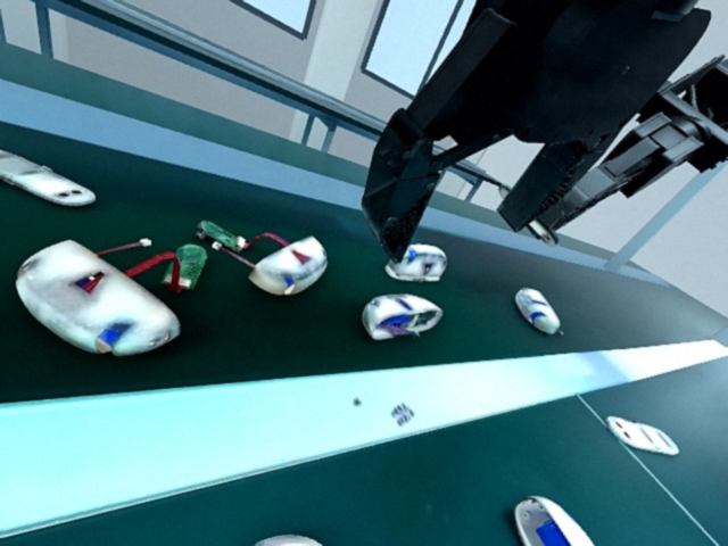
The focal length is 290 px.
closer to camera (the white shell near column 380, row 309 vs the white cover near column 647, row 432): The white shell
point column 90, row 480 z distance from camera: 12.6 centimeters
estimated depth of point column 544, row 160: 19.9 centimeters
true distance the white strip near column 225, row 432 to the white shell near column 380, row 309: 14.8 centimeters
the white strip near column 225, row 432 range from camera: 16.2 centimeters
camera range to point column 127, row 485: 13.0 centimeters
